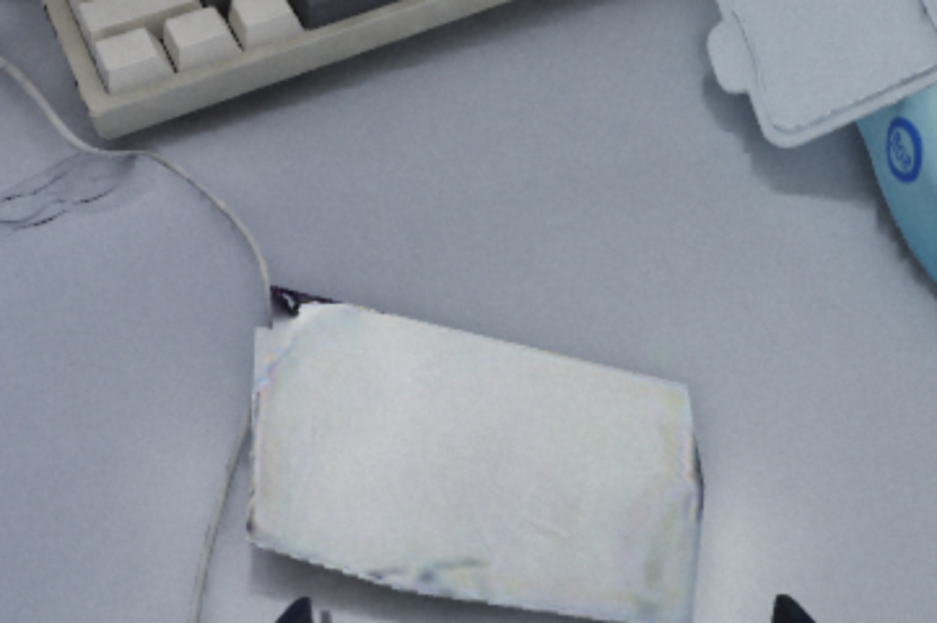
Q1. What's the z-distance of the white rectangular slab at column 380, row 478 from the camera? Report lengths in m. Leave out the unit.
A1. 0.215

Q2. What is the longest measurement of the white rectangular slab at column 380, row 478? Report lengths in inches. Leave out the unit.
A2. 4.5

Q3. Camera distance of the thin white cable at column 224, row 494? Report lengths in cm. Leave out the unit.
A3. 22.2

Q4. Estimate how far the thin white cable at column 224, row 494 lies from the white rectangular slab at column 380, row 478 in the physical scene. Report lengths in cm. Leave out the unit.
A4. 4.1

